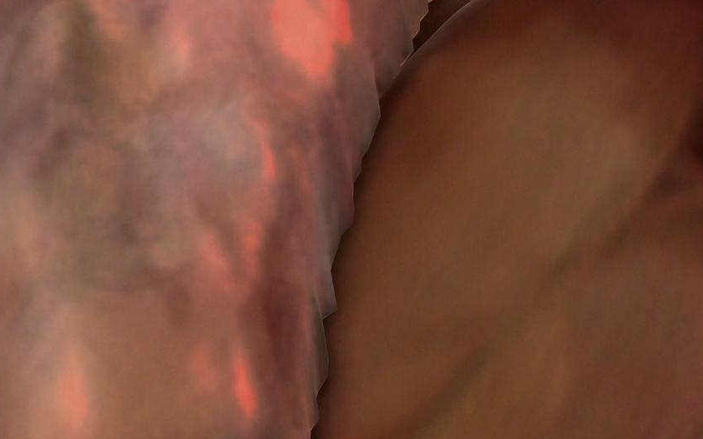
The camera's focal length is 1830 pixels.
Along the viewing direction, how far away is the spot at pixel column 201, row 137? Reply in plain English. 10.3 in.
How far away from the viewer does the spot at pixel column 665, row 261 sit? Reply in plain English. It's roughly 10.5 in from the lens.
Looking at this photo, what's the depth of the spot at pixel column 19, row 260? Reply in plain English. I'd say 10.0 in.
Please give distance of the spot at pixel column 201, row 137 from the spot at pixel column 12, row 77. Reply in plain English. Roughly 1.1 in in a straight line.
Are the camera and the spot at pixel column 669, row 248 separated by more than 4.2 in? Yes
